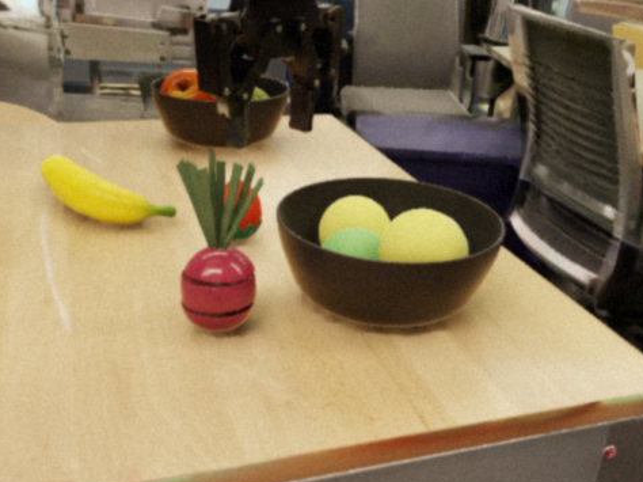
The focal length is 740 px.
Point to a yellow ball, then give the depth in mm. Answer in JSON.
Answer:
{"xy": [433, 245], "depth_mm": 488}

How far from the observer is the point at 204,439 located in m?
0.412

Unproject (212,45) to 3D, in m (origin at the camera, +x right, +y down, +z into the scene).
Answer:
(-0.078, -0.140, 0.533)

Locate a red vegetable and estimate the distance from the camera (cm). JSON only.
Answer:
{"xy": [212, 209], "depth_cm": 48.4}

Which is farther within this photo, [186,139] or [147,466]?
[186,139]

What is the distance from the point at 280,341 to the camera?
510 millimetres

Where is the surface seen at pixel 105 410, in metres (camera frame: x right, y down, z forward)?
(-0.125, 0.098, 0.431)

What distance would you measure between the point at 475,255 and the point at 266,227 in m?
0.250

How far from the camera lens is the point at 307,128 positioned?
63.6 cm

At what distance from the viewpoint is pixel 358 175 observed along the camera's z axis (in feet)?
2.764

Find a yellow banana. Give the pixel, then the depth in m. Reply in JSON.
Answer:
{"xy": [88, 202], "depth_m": 0.670}

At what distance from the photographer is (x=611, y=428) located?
1.569 feet

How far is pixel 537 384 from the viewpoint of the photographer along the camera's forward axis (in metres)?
0.477

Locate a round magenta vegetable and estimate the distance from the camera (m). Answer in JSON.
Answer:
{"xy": [223, 302], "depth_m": 0.491}

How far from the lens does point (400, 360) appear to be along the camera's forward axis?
0.496 metres

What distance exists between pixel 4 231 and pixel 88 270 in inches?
4.56

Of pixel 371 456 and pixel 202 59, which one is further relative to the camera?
pixel 202 59

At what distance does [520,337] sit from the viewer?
1.743ft

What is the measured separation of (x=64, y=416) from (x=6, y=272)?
202mm

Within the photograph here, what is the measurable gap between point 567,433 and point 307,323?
0.188 metres

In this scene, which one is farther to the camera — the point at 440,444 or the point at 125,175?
the point at 125,175
